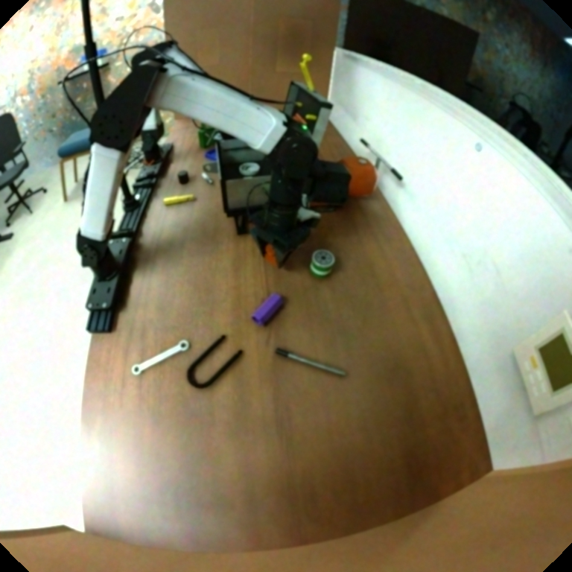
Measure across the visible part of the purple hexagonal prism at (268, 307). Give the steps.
True size ≈ 6.8 cm
Endpoints: (255, 322), (279, 296)
Size in pixels = √((279 − 255)² + (322 − 296)²) = 35 px
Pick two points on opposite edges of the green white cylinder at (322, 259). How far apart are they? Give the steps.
True size ≈ 6.0 cm
Endpoints: (317, 276), (326, 250)
Size in pixels = √((326 − 317)² + (276 − 250)²) = 28 px
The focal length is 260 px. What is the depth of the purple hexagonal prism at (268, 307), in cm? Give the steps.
Distance from the camera = focal length × true size ÷ size in pixels = 260 × 6.8 ÷ 35 = 50.5 cm
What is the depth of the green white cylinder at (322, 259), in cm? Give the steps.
Distance from the camera = focal length × true size ÷ size in pixels = 260 × 6.0 ÷ 28 = 55.7 cm
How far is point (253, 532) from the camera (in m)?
0.28
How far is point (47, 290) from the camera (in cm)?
132.6
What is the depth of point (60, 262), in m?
1.47
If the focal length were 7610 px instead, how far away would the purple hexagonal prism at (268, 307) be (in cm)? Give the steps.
Distance from the camera = focal length × true size ÷ size in pixels = 7610 × 6.8 ÷ 35 = 1478.5 cm
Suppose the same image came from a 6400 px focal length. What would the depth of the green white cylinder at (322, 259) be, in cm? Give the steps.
Distance from the camera = focal length × true size ÷ size in pixels = 6400 × 6.0 ÷ 28 = 1371.4 cm
